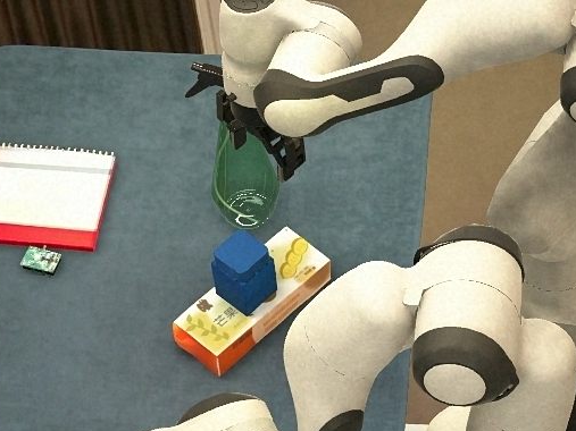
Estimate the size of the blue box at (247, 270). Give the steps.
Real span ≈ 8.5 cm
Endpoints: (222, 242), (261, 286)
Apparent span = √((261 - 222)² + (286 - 242)²) = 59 px
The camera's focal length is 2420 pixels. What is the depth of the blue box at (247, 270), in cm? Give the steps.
Distance = focal length × real span / apparent span = 2420 × 8.5 / 59 = 348.6 cm
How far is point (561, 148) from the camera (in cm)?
303.5
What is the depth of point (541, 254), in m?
3.229
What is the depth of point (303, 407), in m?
2.722
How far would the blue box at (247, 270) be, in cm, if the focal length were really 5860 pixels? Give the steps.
Distance = focal length × real span / apparent span = 5860 × 8.5 / 59 = 844.2 cm
